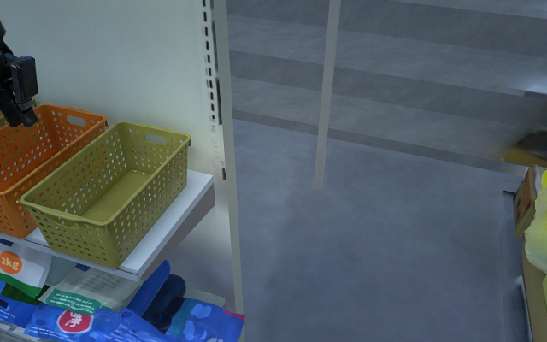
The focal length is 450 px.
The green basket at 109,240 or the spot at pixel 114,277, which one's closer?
the green basket at 109,240
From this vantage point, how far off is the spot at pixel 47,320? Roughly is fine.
40 in
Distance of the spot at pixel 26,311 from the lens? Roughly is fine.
41 in
